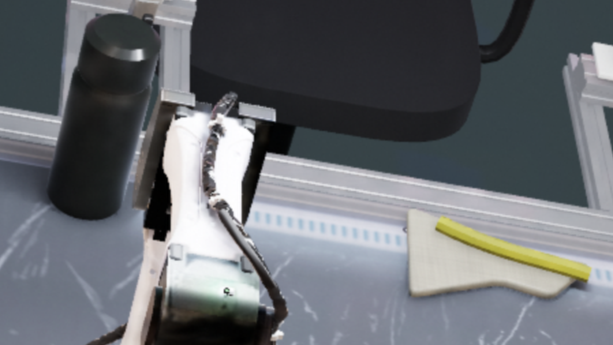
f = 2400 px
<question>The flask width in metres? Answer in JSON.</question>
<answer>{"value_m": 0.08}</answer>
